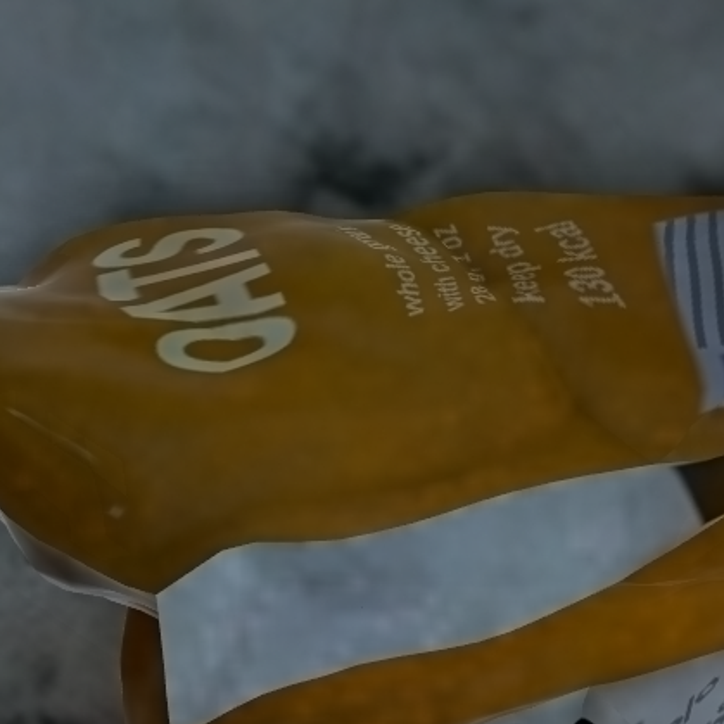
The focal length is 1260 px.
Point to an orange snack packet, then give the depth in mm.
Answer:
(348, 472), 100 mm

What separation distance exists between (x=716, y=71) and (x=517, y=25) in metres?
0.03

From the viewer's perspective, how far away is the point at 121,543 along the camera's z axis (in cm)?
9.4

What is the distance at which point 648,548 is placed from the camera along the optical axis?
0.11 meters

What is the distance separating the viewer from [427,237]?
121mm

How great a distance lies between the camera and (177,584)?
0.292 ft

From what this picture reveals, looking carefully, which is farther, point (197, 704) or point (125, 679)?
point (125, 679)

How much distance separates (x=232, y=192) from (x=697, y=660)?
7.7 cm

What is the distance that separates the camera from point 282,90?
0.500 feet

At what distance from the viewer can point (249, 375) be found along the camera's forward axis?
105 millimetres

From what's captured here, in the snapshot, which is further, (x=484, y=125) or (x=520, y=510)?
(x=484, y=125)

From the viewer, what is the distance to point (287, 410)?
0.10 metres

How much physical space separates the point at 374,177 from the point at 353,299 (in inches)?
1.89

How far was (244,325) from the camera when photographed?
0.11 meters

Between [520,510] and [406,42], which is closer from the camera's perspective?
[520,510]

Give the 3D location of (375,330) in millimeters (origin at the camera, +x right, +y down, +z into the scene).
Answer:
(1, -3, 109)

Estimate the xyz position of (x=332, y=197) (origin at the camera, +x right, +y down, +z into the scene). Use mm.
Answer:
(-4, -21, 156)

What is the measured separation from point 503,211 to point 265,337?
2.8 cm
